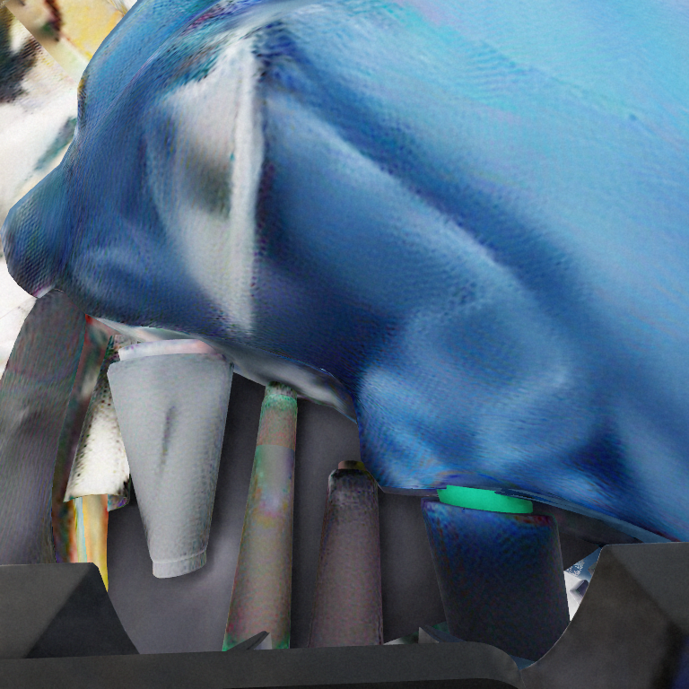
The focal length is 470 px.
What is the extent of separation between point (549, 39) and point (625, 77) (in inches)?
1.27

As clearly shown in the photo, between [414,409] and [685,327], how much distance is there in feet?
0.315

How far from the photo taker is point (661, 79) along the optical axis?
0.157m

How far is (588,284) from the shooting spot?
15.0cm

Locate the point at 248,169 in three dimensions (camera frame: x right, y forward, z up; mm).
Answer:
(-34, 171, 63)

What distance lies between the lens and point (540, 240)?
0.154 meters

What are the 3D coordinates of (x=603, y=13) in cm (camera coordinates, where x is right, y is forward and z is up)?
(9.8, 17.9, 12.5)

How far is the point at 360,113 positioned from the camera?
16.3cm

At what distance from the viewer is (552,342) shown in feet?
0.508

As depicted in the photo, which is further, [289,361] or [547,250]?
[289,361]

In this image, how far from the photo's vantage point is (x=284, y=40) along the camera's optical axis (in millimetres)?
166

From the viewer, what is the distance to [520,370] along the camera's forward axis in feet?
0.530

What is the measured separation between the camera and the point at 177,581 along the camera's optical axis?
0.784ft

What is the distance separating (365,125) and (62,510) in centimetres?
22.7

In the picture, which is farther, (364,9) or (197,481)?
(197,481)

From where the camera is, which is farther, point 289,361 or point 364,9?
point 289,361

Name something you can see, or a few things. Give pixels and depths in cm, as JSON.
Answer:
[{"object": "dark thread cone", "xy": [348, 501], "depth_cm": 22.0}, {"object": "grey thread cone", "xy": [155, 384], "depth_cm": 22.2}]

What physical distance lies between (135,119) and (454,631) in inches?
9.67
